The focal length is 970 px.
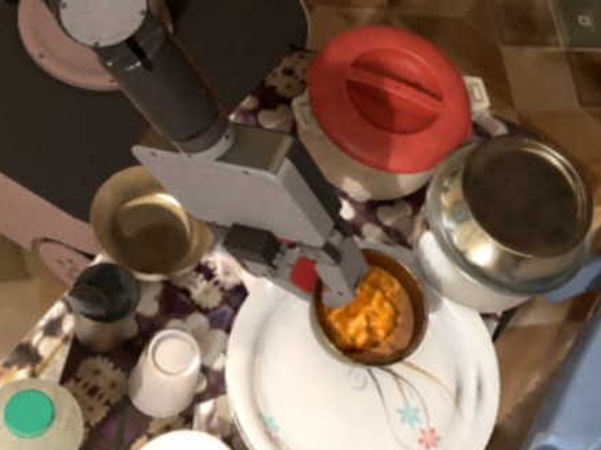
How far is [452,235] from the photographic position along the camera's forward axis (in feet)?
3.321

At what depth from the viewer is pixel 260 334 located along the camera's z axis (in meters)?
1.032

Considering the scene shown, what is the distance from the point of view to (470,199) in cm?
99.1

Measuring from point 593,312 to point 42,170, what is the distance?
0.715 meters

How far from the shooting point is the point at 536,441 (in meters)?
1.111

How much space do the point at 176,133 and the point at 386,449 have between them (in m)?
0.451

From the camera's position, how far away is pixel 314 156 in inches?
44.16

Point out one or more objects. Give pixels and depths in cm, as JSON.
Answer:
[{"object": "red lid", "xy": [368, 83], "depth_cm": 107.8}, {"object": "round metal lid", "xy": [546, 195], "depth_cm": 102.1}]

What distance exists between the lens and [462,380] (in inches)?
41.96

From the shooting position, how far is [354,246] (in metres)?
0.888

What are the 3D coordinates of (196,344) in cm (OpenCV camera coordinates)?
(-9.3, 10.9, 91.1)

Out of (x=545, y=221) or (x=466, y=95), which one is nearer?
(x=545, y=221)

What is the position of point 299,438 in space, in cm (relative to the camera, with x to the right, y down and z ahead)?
(-0.1, 22.0, 100.7)

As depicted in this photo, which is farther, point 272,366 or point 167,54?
point 272,366

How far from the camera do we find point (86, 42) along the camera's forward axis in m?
0.672

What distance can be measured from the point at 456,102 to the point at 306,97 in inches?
6.68

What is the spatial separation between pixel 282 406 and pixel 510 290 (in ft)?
0.871
